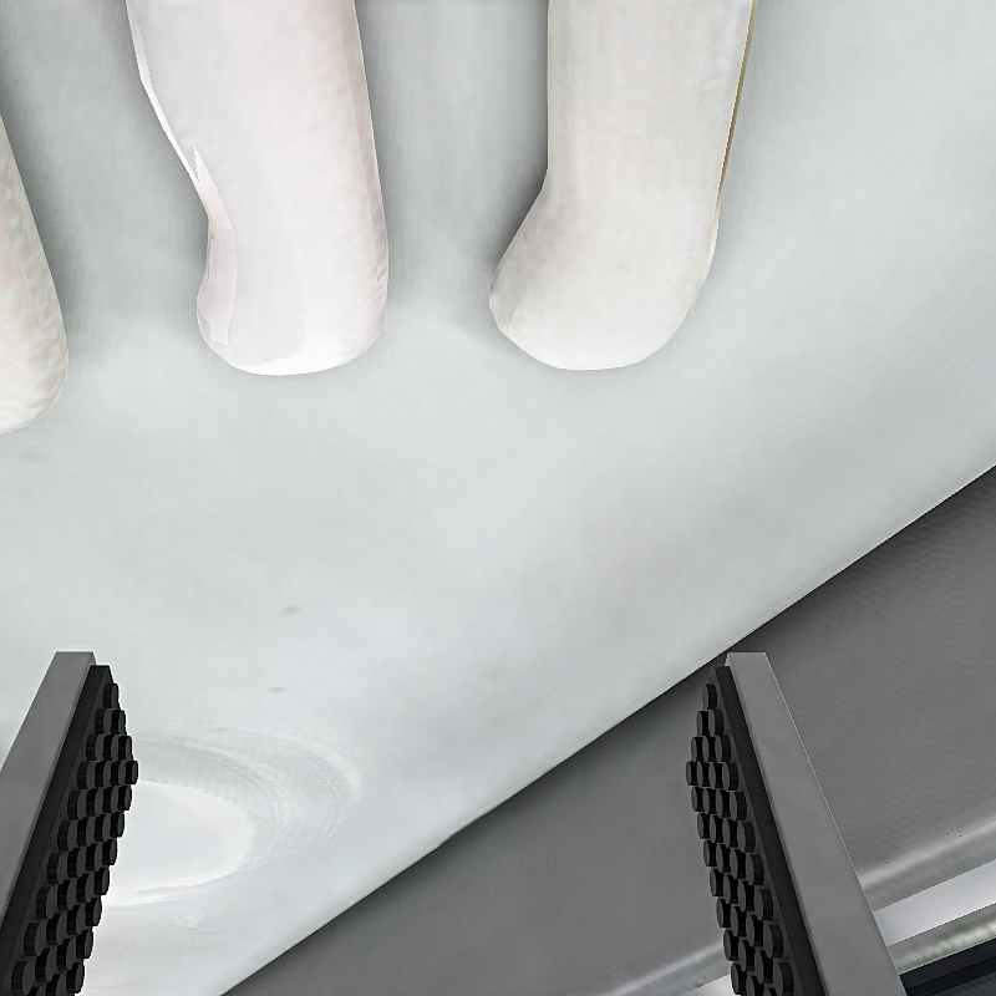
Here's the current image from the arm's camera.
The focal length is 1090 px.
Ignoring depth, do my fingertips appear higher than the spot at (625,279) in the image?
No.
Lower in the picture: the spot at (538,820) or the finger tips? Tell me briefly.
The spot at (538,820) is lower in the picture.
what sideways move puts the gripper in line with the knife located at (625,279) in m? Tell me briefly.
Just about 0.035 m right.
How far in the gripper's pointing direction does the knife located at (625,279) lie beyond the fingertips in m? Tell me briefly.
Looks like 0.070 m.
